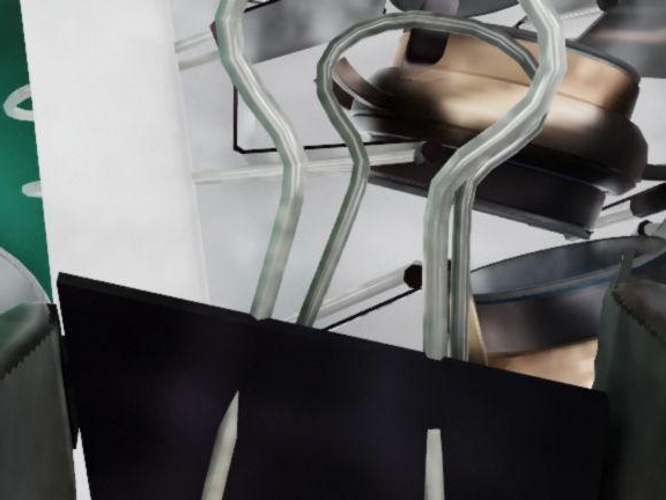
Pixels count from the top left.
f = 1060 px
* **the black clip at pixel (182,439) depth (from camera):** 8cm
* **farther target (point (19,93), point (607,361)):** point (19,93)
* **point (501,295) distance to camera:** 13cm
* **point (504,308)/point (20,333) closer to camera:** point (20,333)
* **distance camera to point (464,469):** 8cm
